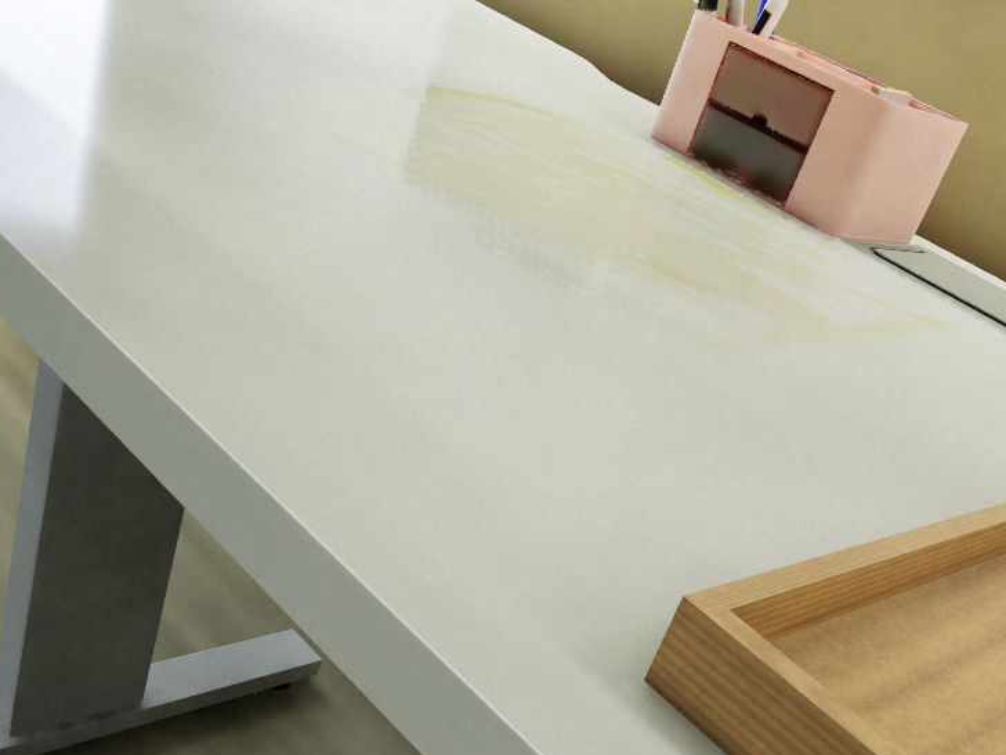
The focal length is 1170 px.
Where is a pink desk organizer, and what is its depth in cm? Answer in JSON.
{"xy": [854, 136], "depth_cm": 82.3}
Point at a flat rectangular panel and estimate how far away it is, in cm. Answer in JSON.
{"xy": [854, 245], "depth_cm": 84.7}
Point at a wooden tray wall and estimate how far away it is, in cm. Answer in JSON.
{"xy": [974, 533], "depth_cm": 36.9}
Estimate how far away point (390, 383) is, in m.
0.364
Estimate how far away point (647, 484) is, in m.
0.369
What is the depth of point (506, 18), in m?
1.254
